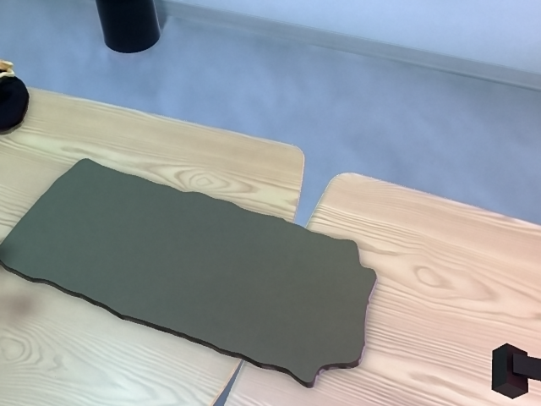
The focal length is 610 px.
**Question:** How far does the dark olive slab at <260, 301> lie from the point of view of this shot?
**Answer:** 87.1 centimeters

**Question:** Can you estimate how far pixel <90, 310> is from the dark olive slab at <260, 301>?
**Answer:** 24.4 centimeters

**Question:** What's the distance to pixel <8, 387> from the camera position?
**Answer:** 80.4 centimeters

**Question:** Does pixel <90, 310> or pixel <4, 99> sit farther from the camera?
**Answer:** pixel <4, 99>

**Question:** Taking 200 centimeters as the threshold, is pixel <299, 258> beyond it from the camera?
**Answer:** no

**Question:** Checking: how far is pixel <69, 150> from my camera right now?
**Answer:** 108.6 centimeters

